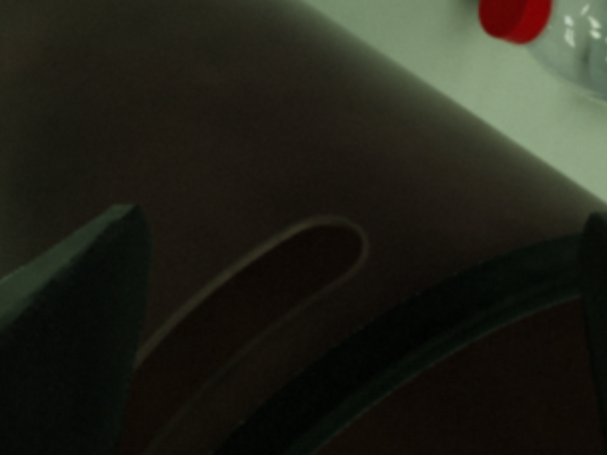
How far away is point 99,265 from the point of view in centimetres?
12.9

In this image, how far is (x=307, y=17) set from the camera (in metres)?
0.32

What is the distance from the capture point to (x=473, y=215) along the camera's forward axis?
0.21 meters

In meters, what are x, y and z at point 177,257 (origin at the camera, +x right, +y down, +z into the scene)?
(-0.027, 0.007, 0.224)

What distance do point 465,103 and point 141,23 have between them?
249mm

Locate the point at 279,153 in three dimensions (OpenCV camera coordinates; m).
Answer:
(-0.005, -0.017, 0.237)

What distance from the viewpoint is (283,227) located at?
0.711ft

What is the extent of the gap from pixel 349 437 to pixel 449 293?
21.5 centimetres

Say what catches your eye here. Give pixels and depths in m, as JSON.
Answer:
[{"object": "clear plastic bottle", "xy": [593, 31], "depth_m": 0.454}]

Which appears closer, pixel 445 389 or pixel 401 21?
pixel 445 389

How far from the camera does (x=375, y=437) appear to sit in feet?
1.26

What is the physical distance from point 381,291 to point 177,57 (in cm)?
11.7

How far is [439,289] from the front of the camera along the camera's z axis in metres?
0.19

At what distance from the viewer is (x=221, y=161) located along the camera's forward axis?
0.24m

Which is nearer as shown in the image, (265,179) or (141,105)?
(265,179)

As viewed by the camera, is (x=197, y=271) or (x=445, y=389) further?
(x=445, y=389)

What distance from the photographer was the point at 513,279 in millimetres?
186

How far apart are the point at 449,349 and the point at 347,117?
0.277ft
